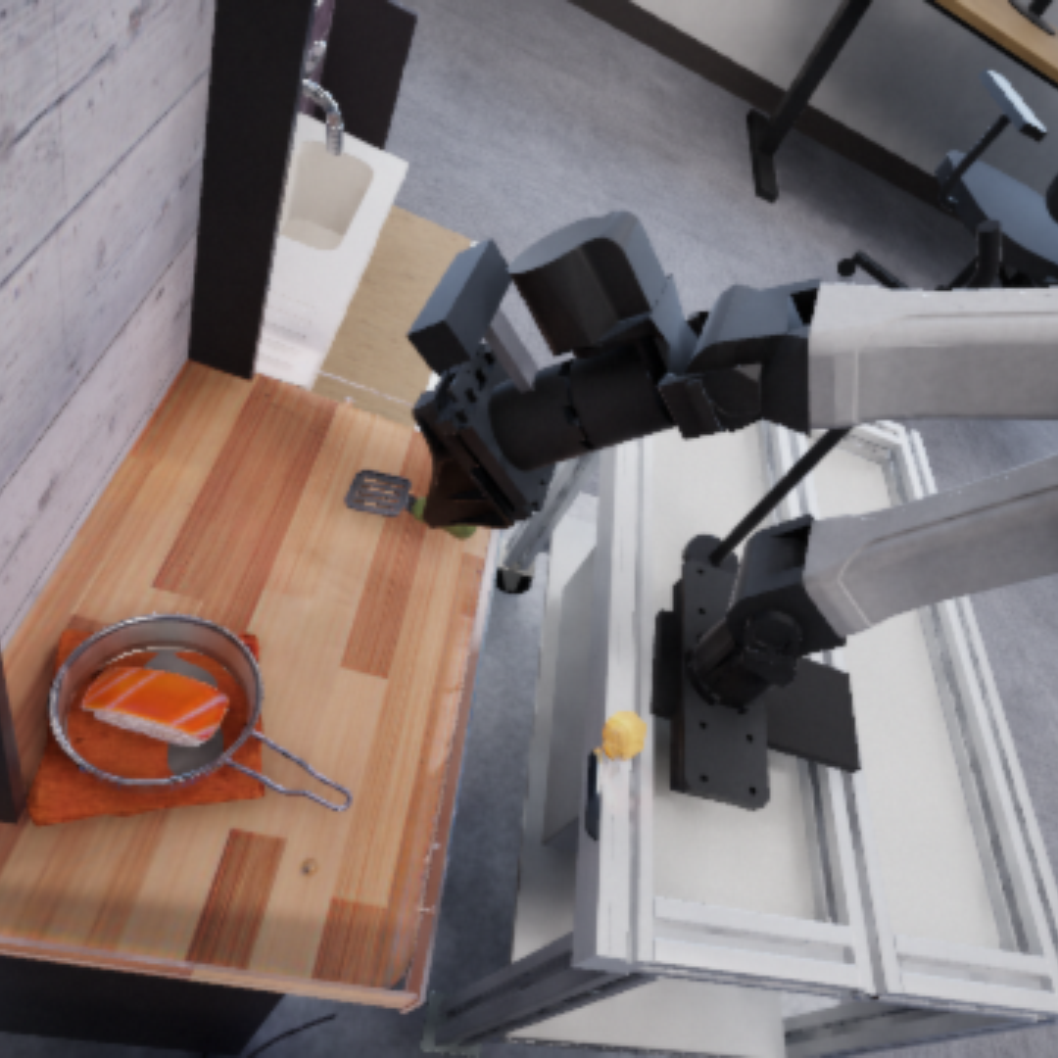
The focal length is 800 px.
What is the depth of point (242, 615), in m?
0.51
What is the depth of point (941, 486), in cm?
212.0
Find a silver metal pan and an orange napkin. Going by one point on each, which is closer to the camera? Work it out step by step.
Silver metal pan: pixel (163, 633), depth ≈ 46.1 cm
Orange napkin: pixel (54, 803), depth ≈ 40.2 cm
Comparison: 40.2 < 46.1
Answer: orange napkin
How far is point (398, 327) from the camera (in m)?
0.90
